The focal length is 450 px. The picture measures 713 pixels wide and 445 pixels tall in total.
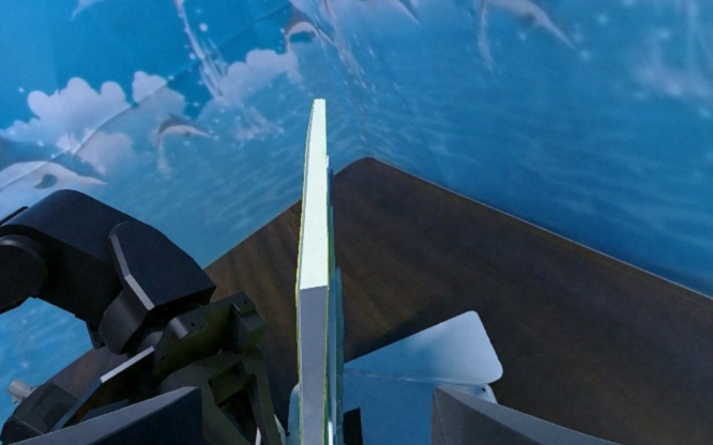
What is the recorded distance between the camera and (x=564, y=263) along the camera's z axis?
1.145 ft

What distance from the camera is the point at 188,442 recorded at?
2.78 inches

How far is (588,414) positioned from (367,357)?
157mm

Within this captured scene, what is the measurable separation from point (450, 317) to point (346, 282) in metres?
0.131

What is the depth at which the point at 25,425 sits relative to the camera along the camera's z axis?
211mm

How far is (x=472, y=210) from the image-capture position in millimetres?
455

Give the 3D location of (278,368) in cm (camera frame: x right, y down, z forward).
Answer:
(-7.2, 13.0, 41.1)

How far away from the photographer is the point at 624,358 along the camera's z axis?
0.905 ft

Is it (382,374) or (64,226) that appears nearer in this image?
(382,374)

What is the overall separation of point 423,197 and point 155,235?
0.301 metres

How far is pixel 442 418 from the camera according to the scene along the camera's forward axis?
7.4 cm

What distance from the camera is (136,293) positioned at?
0.277m

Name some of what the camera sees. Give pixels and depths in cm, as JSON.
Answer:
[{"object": "yellow book", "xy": [312, 388], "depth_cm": 11.0}]

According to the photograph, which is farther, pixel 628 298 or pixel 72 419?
pixel 628 298

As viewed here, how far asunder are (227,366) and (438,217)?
0.879ft

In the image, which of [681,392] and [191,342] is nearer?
[681,392]

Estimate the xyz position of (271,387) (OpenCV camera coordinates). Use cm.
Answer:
(-7.5, 14.1, 39.6)

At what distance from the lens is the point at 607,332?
0.293 meters
